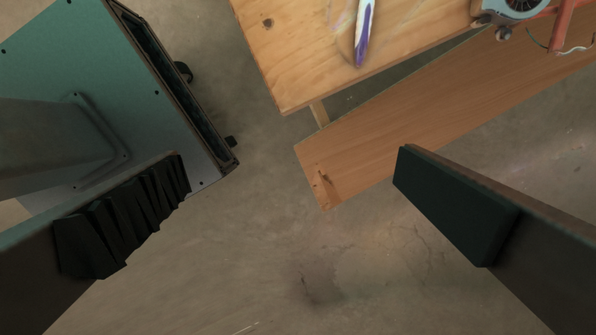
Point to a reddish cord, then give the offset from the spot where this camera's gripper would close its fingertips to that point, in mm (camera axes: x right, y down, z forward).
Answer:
[558, 32], offset (228, -117, 77)

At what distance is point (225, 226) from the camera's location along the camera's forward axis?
3.356 ft

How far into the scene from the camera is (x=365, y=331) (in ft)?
4.005

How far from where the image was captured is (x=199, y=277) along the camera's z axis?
43.23 inches

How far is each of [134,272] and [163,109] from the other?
1.119 metres

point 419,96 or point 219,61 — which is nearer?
point 419,96

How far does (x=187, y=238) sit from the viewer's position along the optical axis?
1035 mm

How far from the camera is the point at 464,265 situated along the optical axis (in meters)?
1.116

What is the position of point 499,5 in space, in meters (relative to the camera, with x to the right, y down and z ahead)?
(0.161, -0.129, 0.153)

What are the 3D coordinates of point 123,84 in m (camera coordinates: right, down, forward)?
(-0.420, -0.199, 0.460)

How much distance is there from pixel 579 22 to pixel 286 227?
1.155 metres

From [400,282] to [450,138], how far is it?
39.28 inches

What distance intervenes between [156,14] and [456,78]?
3.604 ft

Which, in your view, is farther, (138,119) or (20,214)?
(20,214)

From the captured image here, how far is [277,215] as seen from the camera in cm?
101.4

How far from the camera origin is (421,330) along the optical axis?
1.226 metres

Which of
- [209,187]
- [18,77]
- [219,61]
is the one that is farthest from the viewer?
[209,187]

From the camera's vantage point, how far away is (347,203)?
3.298 ft
